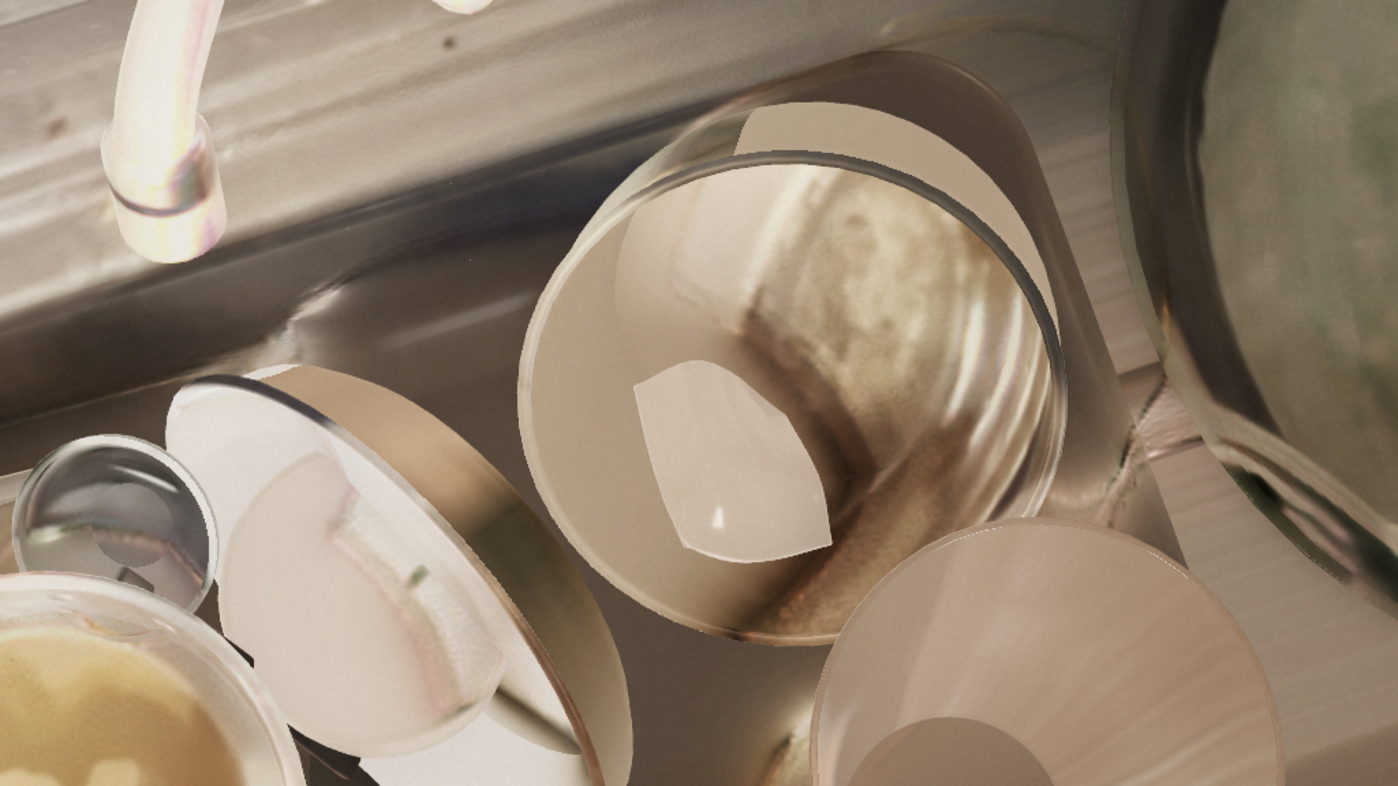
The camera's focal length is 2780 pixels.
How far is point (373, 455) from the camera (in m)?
0.843
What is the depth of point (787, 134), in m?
0.879
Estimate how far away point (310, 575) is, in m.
0.949
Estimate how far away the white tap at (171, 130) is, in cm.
57.2
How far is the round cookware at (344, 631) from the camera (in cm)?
96.6
